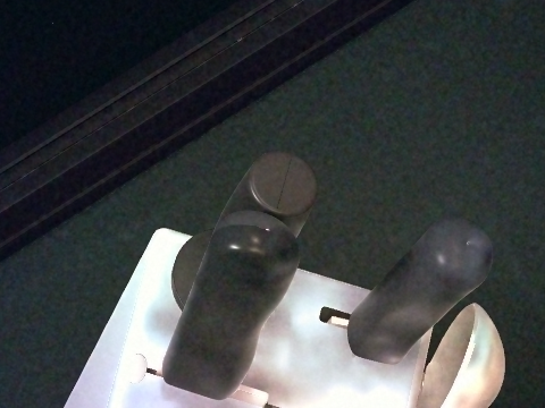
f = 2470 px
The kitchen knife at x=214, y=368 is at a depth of 50.5 cm.
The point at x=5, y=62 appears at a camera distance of 69.2 cm.
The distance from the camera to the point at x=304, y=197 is 48.5 cm.
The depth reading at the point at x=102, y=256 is 70.4 cm.
